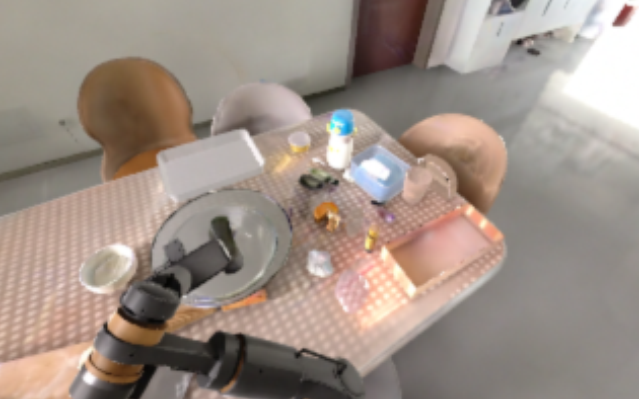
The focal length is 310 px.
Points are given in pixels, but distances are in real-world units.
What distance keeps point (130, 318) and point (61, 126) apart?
214.9 centimetres

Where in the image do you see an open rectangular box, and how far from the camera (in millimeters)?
(449, 237), 861 millimeters

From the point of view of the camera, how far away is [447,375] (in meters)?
1.34

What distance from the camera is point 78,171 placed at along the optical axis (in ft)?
6.54

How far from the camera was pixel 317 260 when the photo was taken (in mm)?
763

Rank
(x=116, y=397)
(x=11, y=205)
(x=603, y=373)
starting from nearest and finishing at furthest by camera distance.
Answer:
(x=116, y=397) < (x=603, y=373) < (x=11, y=205)

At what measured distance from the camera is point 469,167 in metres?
1.11

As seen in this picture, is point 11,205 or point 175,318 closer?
point 175,318

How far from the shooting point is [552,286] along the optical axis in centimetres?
157.5

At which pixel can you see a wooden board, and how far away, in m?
(29, 377), 0.637 m

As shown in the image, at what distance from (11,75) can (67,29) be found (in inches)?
15.14

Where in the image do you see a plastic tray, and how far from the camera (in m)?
(218,167), 1.012 m

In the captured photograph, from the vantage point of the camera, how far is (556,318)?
148.0cm

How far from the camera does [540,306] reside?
59.56 inches

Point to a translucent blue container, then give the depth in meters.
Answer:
(380, 171), 0.901 meters

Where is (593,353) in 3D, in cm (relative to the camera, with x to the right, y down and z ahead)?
(118.5, 63.6, 139.5)

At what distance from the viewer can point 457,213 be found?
0.90 meters

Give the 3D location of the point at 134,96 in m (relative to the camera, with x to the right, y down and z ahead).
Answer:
(-0.838, -0.493, 1.363)

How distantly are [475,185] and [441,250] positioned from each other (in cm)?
39.0

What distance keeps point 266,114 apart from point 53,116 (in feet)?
4.78

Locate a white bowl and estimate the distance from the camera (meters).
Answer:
[108,260], 0.782 meters

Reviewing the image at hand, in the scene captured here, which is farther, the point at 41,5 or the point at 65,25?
the point at 65,25
